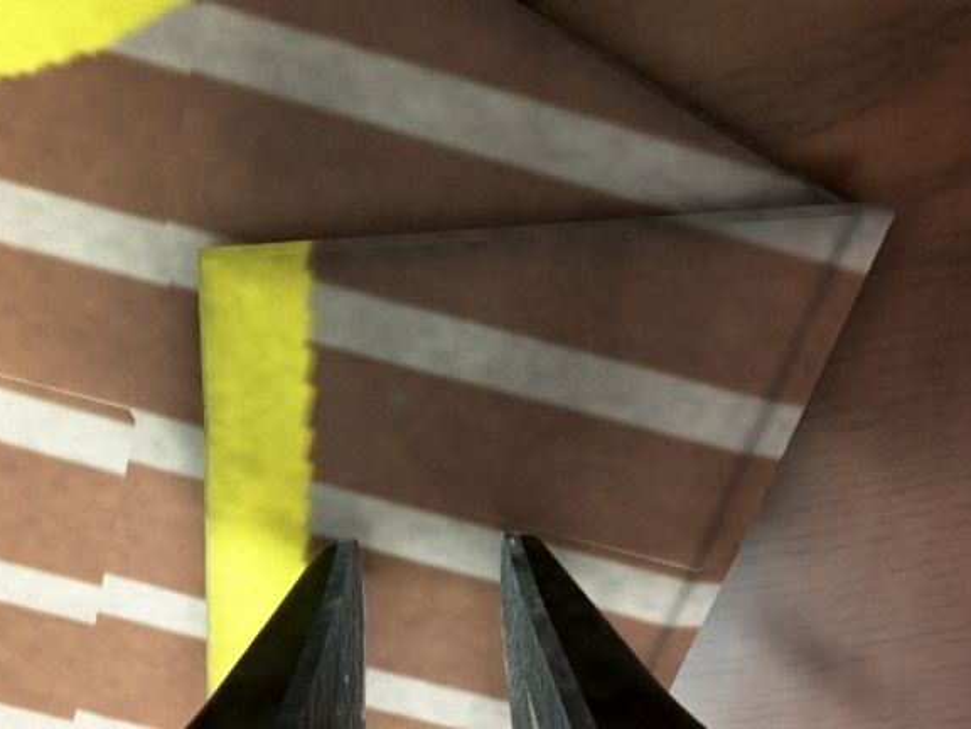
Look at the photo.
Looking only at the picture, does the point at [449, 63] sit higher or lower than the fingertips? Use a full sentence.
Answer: In the picture, the point at [449, 63] appears higher than the fingertips.
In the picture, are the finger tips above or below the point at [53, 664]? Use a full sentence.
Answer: The finger tips appear above the point at [53, 664] in the picture.
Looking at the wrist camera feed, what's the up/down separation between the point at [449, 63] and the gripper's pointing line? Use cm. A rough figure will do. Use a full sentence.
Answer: Relative to where the jaws point in the wrist view, the point at [449, 63] is 6 centimeters up.
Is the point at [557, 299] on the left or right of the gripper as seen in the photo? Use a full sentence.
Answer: Relative to the end effector, the point at [557, 299] falls on the right.
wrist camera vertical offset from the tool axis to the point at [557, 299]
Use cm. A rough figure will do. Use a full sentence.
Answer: According to the wrist camera, the point at [557, 299] sits relative to the claw's center line at 3 centimeters up.
